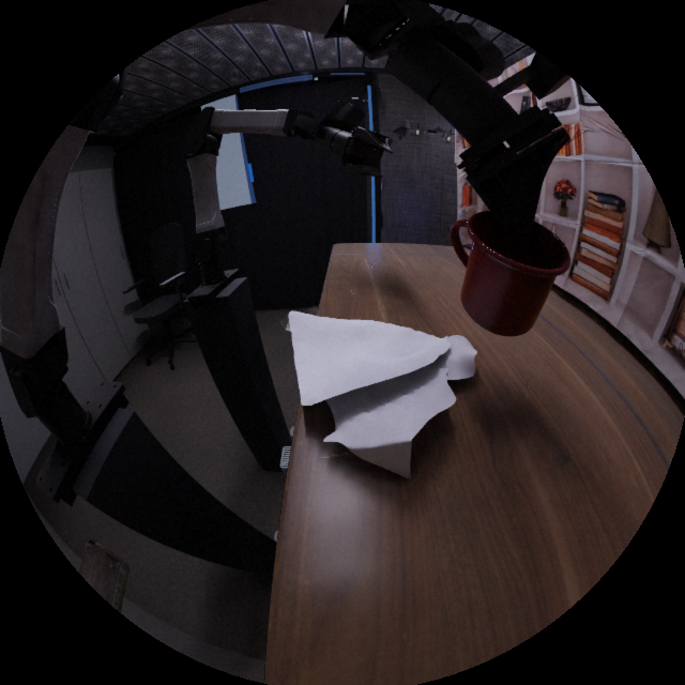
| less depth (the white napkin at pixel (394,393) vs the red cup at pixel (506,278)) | red cup |
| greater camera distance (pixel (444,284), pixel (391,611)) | pixel (444,284) |
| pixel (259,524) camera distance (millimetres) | 771 |
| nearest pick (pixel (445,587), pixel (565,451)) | pixel (445,587) |
